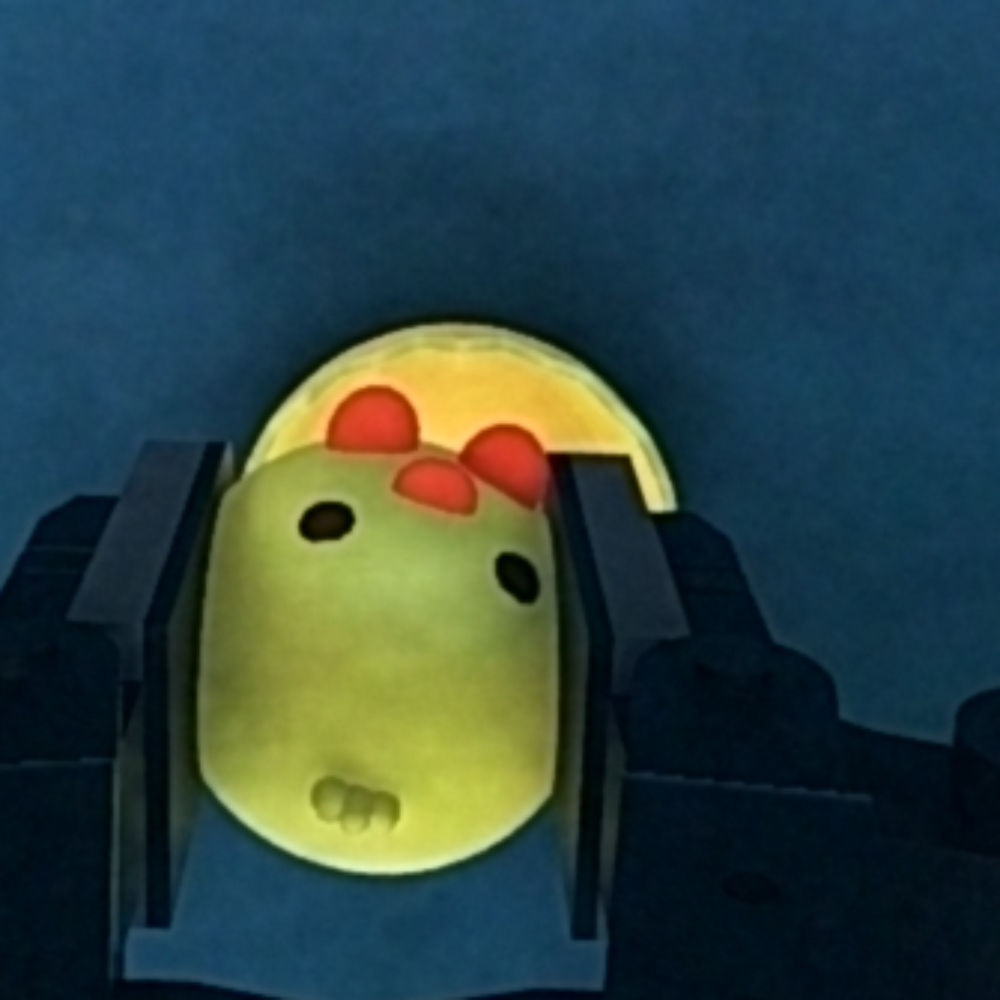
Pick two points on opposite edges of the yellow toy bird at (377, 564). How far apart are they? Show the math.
Actual size ≈ 3.6 cm
Endpoints: (377, 385), (377, 870)
Size in the image = 870 − 385 = 485 px
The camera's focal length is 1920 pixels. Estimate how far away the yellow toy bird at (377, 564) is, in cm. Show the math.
Depth = focal length × actual size / size in the image = 1920 × 3.6 / 485 = 14.3 cm
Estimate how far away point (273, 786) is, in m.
0.14
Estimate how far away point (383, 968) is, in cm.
23.3
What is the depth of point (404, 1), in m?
0.20
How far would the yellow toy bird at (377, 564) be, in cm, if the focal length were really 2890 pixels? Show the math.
Depth = focal length × actual size / size in the image = 2890 × 3.6 / 485 = 21.5 cm
